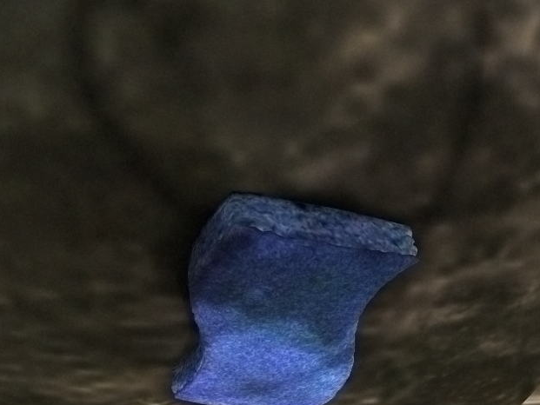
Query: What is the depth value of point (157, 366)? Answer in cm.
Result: 24.2cm from the camera.
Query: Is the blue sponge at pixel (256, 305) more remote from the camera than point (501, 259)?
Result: no
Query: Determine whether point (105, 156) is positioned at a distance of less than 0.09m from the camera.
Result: no
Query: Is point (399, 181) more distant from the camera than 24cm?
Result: no
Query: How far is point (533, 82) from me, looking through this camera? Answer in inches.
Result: Somewhere near 6.4in.
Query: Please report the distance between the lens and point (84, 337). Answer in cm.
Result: That's 22.3cm.
